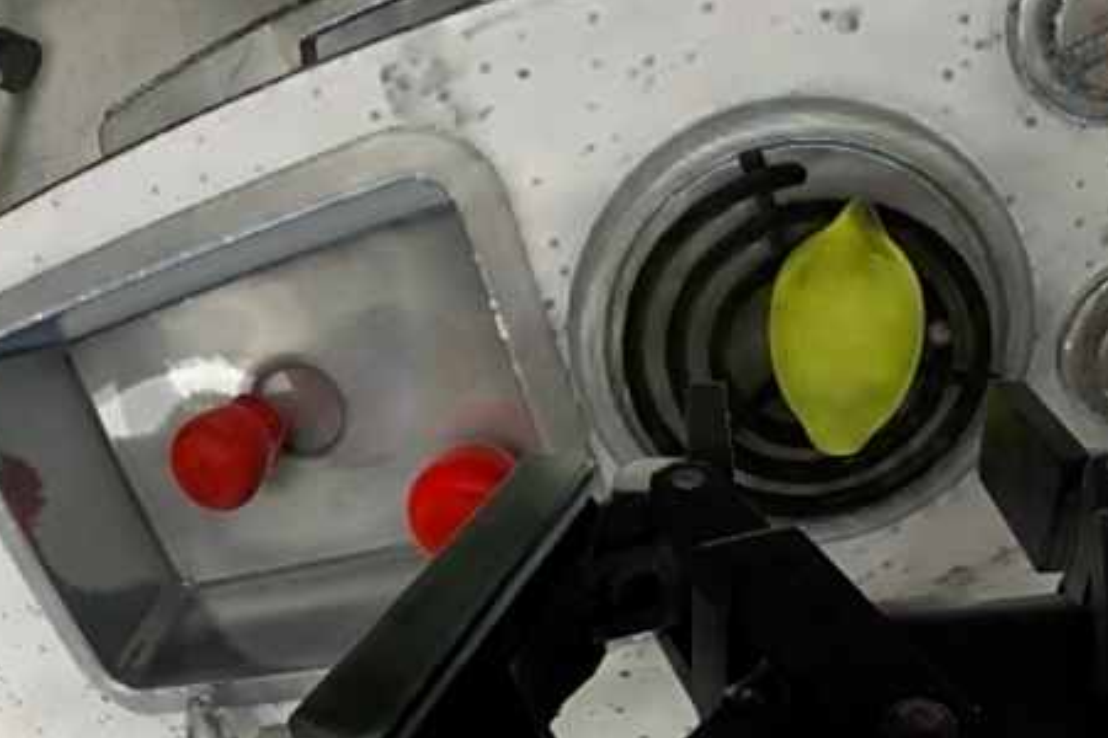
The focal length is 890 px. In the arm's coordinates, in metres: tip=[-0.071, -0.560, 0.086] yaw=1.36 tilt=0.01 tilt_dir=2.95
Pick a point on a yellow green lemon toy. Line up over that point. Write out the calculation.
Yellow green lemon toy: pixel (818, 293)
Going straight down, the gripper lands at: (829, 351)
Offset right in the image ≈ -0.003 m
Offset up in the image ≈ 0.012 m
Image right, in the arm's axes = (cos(yaw), sin(yaw)) = (cos(1.36), sin(1.36)) = (0.209, 0.978)
Image up, in the arm's axes = (-sin(yaw), cos(yaw)) = (-0.978, 0.209)
Move = offset right × image right + offset up × image up = -0.003 × (0.209, 0.978) + 0.012 × (-0.978, 0.209) = (-0.012, 0.000) m
New position = tip + move = (-0.071, -0.560) + (-0.012, 0.000) = (-0.083, -0.560) m
Length of the move = √((-0.012)² + 0.000²) = 0.012 m
Lined up before the move (within 0.02 m)? 0.012 < 0.02, so yes
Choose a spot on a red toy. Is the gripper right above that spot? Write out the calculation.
Red toy: pixel (232, 439)
Going straight down, the gripper lands at: (829, 351)
Offset right in the image ≈ -0.199 m
Offset up in the image ≈ -0.060 m
Image right, in the arm's axes = (cos(yaw), sin(yaw)) = (cos(1.36), sin(1.36)) = (0.209, 0.978)
Image up, in the arm's axes = (-sin(yaw), cos(yaw)) = (-0.978, 0.209)
Move = offset right × image right + offset up × image up = -0.199 × (0.209, 0.978) + (-0.060) × (-0.978, 0.209) = (0.017, -0.207) m
New position = tip + move = (-0.071, -0.560) + (0.017, -0.207) = (-0.054, -0.767) m
Length of the move = √(0.017² + (-0.207)²) = 0.208 m
Lined up (within 0.02 m)? 0.208 ≥ 0.02, so no
